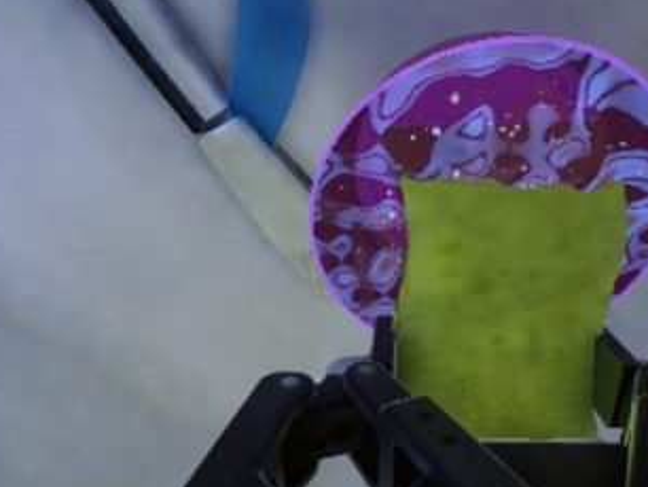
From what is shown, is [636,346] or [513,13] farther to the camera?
[636,346]

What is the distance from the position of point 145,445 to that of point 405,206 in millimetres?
226

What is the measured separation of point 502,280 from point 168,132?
0.137 meters

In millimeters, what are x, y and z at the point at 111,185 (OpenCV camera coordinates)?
(-82, -19, 221)

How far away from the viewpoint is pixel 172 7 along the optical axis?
0.176 meters

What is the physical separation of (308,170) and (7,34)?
0.334ft

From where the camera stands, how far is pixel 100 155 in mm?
213

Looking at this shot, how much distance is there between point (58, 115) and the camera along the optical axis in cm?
20.5

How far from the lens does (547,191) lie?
0.140 meters

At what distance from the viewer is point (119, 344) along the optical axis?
0.283m

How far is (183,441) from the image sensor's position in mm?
300

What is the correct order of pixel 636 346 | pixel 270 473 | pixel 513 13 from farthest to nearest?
pixel 636 346 → pixel 513 13 → pixel 270 473

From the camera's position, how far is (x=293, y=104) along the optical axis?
7.42 inches

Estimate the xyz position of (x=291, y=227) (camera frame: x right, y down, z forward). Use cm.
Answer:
(-1.0, -0.4, 20.4)

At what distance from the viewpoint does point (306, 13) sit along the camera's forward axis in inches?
6.59

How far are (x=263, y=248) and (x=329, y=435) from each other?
0.129 m

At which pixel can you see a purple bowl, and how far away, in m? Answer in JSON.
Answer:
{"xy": [596, 138], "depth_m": 0.129}
